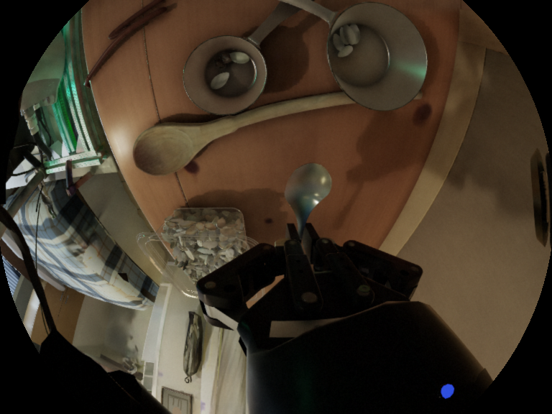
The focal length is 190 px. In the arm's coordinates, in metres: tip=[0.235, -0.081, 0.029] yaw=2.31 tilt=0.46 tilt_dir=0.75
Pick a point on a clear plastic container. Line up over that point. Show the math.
Clear plastic container: at (159, 253)
Spot straight below the gripper: (290, 189)
Offset right in the image ≈ -0.163 m
Offset up in the image ≈ -0.053 m
Image right, in the arm's axes = (cos(yaw), sin(yaw)) = (cos(2.31), sin(2.31)) = (-0.674, 0.739)
Image up, in the arm's axes = (-sin(yaw), cos(yaw)) = (-0.739, -0.674)
Move = offset right * image right + offset up * image up = -0.163 * (-0.674, 0.739) + (-0.053) * (-0.739, -0.674) = (0.149, -0.085) m
Goal = tip + move = (0.235, -0.081) + (0.149, -0.085) = (0.384, -0.166) m
Distance to move = sqrt(0.149^2 + (-0.085)^2) = 0.172 m
Lined up before moving (within 0.02 m)? 0.172 >= 0.02, so no
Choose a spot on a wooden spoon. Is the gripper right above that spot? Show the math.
Wooden spoon: at (166, 145)
Spot straight below the gripper: (290, 189)
Offset right in the image ≈ -0.131 m
Offset up in the image ≈ 0.063 m
Image right, in the arm's axes = (cos(yaw), sin(yaw)) = (cos(2.31), sin(2.31)) = (-0.674, 0.739)
Image up, in the arm's axes = (-sin(yaw), cos(yaw)) = (-0.739, -0.674)
Move = offset right * image right + offset up * image up = -0.131 * (-0.674, 0.739) + 0.063 * (-0.739, -0.674) = (0.042, -0.139) m
Goal = tip + move = (0.235, -0.081) + (0.042, -0.139) = (0.277, -0.220) m
Distance to move = sqrt(0.042^2 + (-0.139)^2) = 0.145 m
Lined up (within 0.02 m)? 0.145 >= 0.02, so no
